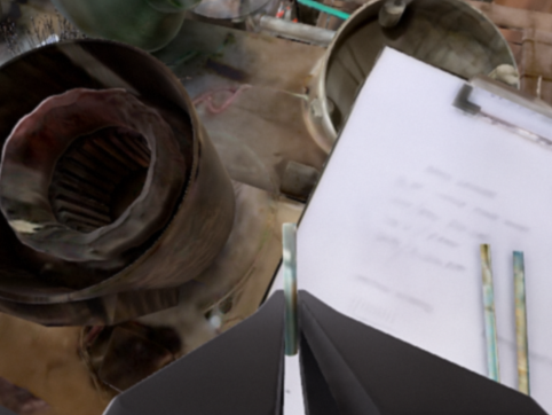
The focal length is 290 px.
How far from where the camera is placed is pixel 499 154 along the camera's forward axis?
0.622 feet

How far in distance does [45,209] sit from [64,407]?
0.180m

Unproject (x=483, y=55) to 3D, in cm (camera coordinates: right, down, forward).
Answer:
(17.8, -13.0, 24.7)

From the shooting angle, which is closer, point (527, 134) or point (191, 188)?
point (191, 188)

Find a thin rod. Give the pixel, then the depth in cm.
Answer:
(494, 373), 17.0 cm

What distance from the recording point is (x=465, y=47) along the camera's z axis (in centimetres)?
25.1

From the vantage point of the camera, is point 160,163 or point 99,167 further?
point 99,167

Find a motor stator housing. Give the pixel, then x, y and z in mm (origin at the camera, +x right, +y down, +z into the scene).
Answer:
(85,275), at (-124, 44, 186)

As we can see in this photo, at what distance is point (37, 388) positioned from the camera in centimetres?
24.4

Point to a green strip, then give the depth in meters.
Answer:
(336, 13), 0.399 meters

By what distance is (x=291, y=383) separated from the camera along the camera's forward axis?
0.173 metres

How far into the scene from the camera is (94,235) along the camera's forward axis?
158 millimetres

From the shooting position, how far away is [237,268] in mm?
270

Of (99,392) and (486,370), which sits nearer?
(486,370)

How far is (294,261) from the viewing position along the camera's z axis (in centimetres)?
10.5

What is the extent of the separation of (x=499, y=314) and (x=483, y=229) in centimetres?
5.3

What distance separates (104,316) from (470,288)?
21.7cm

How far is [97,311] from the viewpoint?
0.516 feet

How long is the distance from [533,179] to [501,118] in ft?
0.147

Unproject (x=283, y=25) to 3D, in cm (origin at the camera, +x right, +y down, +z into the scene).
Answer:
(0.9, -23.5, 37.3)
